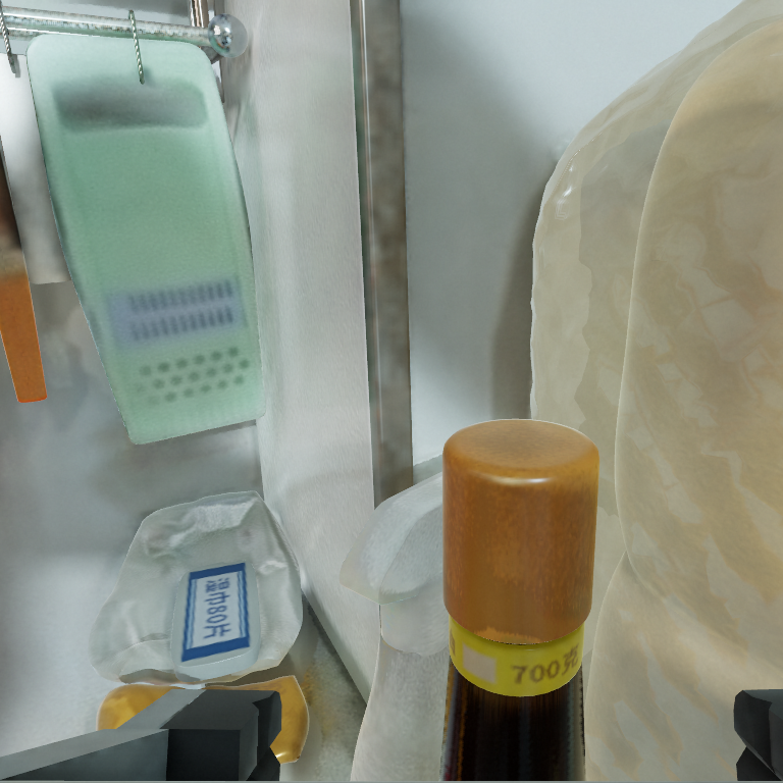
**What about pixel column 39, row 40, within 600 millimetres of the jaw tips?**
yes

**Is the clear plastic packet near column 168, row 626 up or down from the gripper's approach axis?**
down

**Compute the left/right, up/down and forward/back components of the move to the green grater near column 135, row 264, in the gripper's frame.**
223 millimetres left, 177 millimetres up and 306 millimetres forward

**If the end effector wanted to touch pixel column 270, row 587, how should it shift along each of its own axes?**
155 millimetres left, 47 millimetres down and 409 millimetres forward

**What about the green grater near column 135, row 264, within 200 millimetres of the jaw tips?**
no

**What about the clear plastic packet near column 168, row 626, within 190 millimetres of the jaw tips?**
no

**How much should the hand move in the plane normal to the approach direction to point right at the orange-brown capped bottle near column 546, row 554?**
10 millimetres right and 23 millimetres up

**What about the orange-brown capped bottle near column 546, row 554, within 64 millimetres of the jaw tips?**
yes

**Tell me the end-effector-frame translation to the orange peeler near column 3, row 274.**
285 millimetres left, 159 millimetres up and 275 millimetres forward

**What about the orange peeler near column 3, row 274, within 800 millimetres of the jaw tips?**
yes

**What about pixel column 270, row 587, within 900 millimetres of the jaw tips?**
yes

